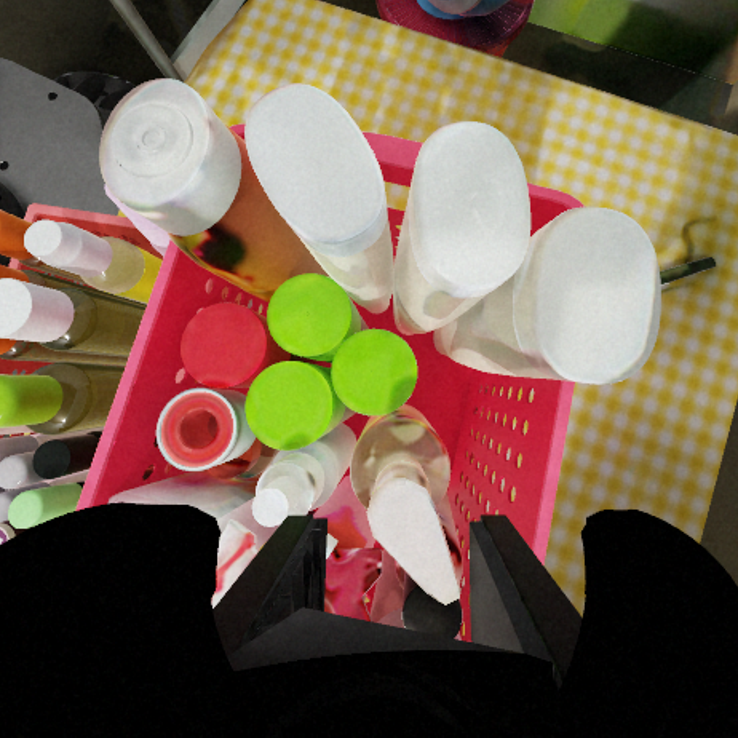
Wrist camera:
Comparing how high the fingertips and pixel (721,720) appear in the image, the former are higher.
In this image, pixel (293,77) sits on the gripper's left.
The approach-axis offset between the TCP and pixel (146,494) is 69 millimetres.
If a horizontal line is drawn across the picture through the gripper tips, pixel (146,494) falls above it.
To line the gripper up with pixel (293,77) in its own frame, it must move 315 millimetres up.
